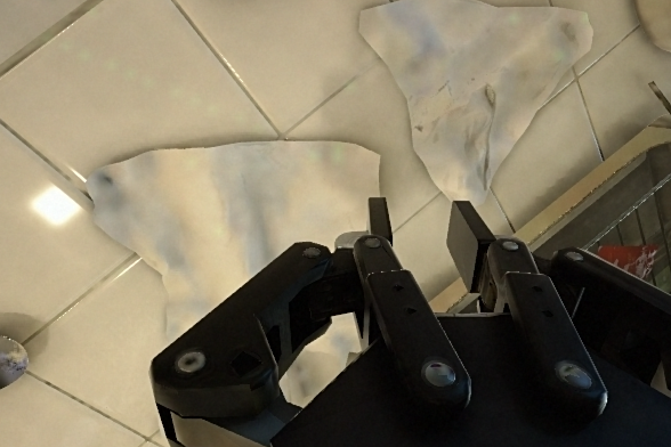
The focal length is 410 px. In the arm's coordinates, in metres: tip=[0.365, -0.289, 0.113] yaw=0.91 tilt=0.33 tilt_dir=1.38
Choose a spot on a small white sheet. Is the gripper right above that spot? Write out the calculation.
Small white sheet: pixel (454, 47)
Going straight down, the gripper lands at: (337, 168)
Offset right in the picture ≈ 0.084 m
Offset up in the picture ≈ 0.081 m
Picture right, in the arm's axes = (cos(yaw), sin(yaw)) = (cos(0.91), sin(0.91)) = (0.614, 0.790)
Picture up, in the arm's axes = (-sin(yaw), cos(yaw)) = (-0.790, 0.614)
Move = offset right × picture right + offset up × picture up = 0.084 × (0.614, 0.790) + 0.081 × (-0.790, 0.614) = (-0.012, 0.116) m
Target = tip + move = (0.365, -0.289) + (-0.012, 0.116) = (0.353, -0.173) m
Distance to move = √((-0.012)² + 0.116²) = 0.117 m
Lined up (within 0.02 m)? 0.117 ≥ 0.02, so no
